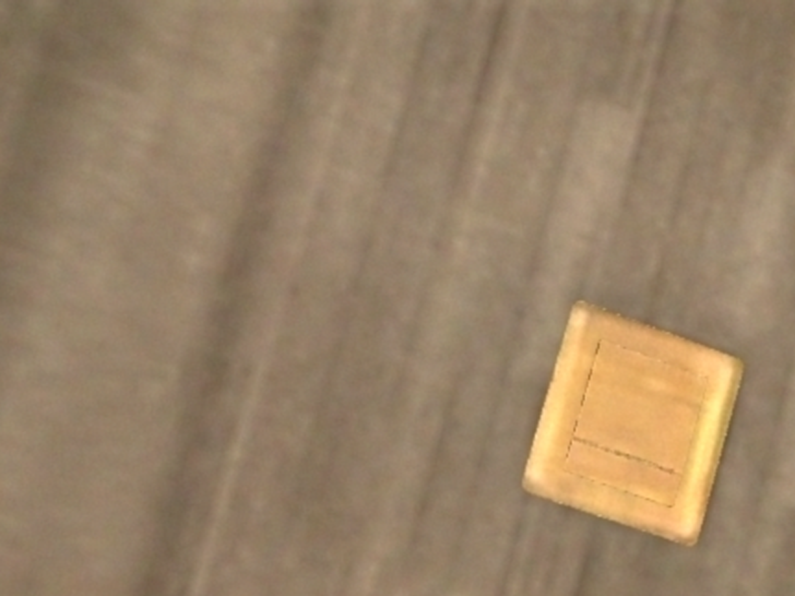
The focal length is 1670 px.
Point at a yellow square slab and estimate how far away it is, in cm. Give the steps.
Pixel: (718, 371)
Opposite edges: (607, 518), (662, 330)
Span in pixels = √((662 - 607)² + (518 - 330)²) = 196 px
Actual span ≈ 12.1 cm
Distance = focal length · actual span / span in pixels = 1670 · 12.1 / 196 = 103.1 cm
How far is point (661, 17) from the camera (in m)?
1.050
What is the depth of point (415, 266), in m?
0.990
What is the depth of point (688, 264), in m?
1.045
